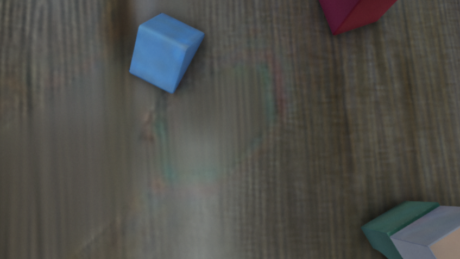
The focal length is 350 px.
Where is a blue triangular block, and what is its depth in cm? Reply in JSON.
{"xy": [160, 37], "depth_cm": 18.6}
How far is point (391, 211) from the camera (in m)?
0.191
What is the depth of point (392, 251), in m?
0.170
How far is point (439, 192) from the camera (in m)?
0.198
